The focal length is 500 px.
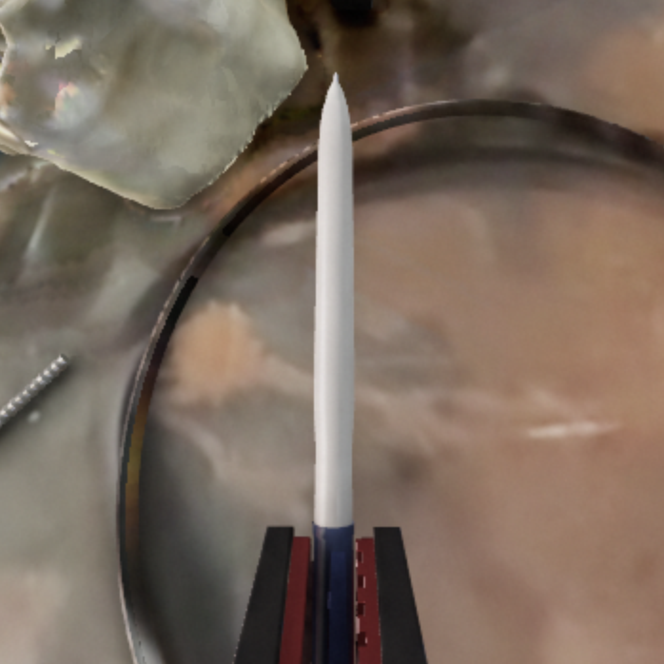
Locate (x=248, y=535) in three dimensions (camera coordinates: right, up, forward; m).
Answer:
(-0.030, -0.064, 0.213)

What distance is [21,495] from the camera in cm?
22.2

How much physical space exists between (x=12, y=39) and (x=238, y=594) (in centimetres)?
20.5

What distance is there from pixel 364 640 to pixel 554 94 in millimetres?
236

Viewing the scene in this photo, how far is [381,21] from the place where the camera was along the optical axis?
224 mm

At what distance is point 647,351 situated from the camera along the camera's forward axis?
0.213m

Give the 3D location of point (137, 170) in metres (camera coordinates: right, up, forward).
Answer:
(-0.081, 0.072, 0.199)

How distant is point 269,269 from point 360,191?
0.173 ft

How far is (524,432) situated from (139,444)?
148 millimetres

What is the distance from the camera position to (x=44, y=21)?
0.148 metres

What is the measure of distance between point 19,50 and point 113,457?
0.155 metres

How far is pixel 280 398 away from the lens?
214 millimetres

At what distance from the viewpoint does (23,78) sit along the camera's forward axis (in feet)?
0.498

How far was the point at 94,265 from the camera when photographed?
223 millimetres

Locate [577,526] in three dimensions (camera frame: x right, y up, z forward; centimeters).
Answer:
(9.1, -6.2, 21.3)

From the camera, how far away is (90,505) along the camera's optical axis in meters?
0.222

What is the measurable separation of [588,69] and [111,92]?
225 mm

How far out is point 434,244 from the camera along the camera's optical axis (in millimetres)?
214
